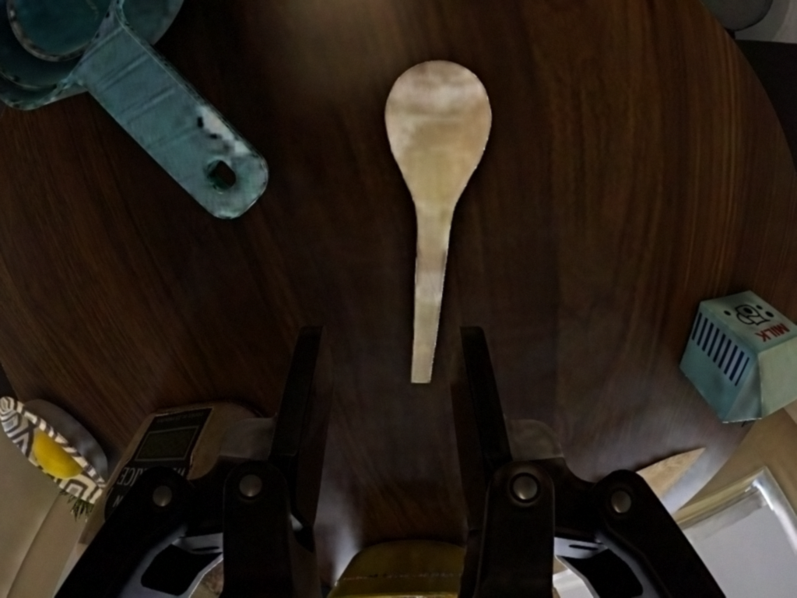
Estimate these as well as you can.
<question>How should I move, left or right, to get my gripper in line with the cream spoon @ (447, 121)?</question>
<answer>right</answer>
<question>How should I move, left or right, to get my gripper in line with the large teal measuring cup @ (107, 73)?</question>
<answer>left</answer>
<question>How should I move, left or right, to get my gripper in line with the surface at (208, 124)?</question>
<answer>left</answer>
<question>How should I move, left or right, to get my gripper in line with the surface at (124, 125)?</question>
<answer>left</answer>
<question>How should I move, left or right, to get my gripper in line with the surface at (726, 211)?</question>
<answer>right</answer>
